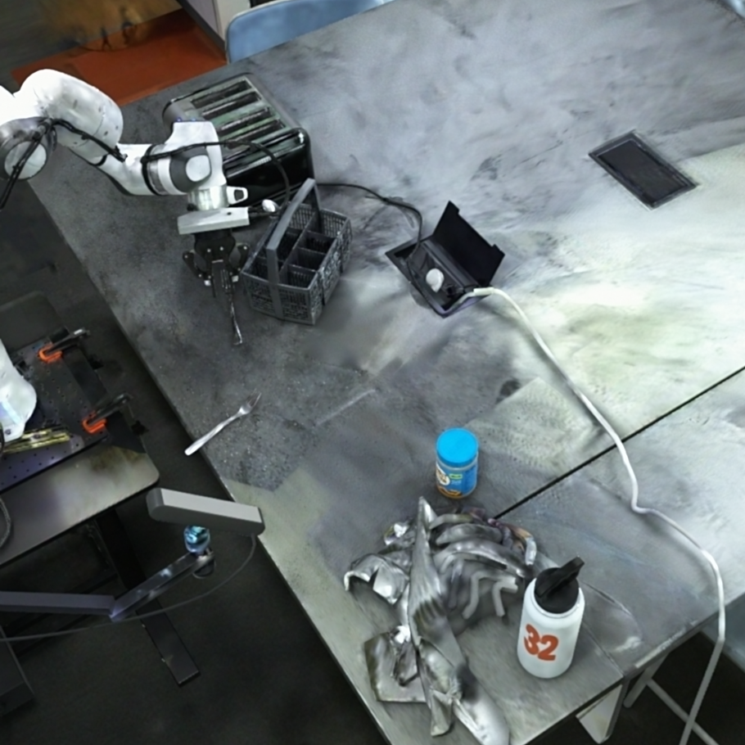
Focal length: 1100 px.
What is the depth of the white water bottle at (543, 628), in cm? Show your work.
Real span ≈ 8.9 cm
Edges: (520, 623), (577, 636)
Span in pixels = √((577 - 520)² + (636 - 623)²) = 58 px
Distance from the camera = focal length · real span / span in pixels = 1100 · 8.9 / 58 = 168.8 cm
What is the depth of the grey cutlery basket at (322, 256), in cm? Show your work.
Real span ≈ 25.7 cm
Edges: (267, 315), (325, 208)
Span in pixels = √((325 - 267)² + (315 - 208)²) = 122 px
Distance from the camera = focal length · real span / span in pixels = 1100 · 25.7 / 122 = 231.7 cm
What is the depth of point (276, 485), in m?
2.038
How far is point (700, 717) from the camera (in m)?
2.727
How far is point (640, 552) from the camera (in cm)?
194.7
